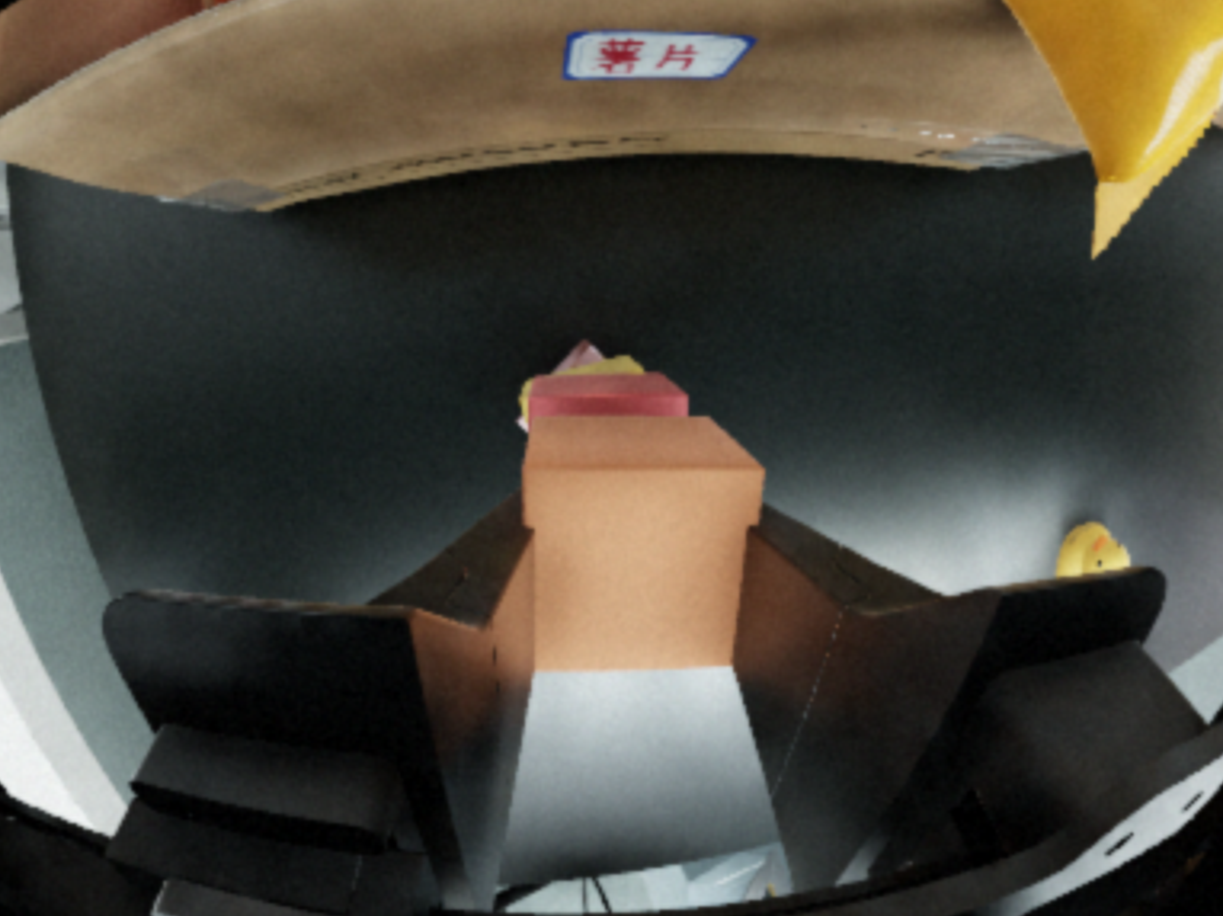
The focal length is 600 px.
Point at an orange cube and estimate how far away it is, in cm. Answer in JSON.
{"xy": [664, 514], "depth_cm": 8.6}
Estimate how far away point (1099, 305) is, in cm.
21.2
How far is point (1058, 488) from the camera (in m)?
0.241
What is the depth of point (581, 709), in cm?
27.5
